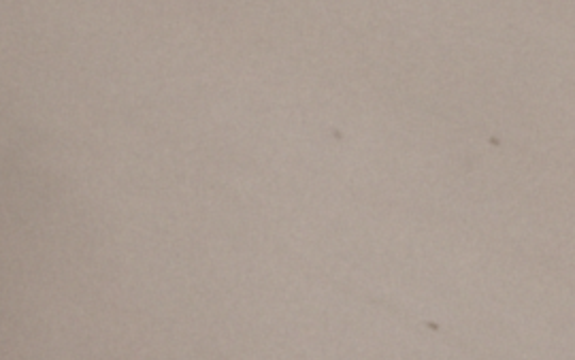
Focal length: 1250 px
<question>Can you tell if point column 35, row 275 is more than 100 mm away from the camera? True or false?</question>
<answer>True.</answer>
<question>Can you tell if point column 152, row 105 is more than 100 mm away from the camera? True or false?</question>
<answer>True.</answer>
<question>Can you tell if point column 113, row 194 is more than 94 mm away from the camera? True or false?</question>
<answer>True.</answer>
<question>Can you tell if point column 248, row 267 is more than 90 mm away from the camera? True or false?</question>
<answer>True.</answer>
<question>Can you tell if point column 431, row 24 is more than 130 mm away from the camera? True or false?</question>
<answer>True.</answer>
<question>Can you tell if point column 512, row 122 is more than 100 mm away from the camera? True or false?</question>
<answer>True.</answer>
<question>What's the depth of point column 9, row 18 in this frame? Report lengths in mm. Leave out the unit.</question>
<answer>233</answer>
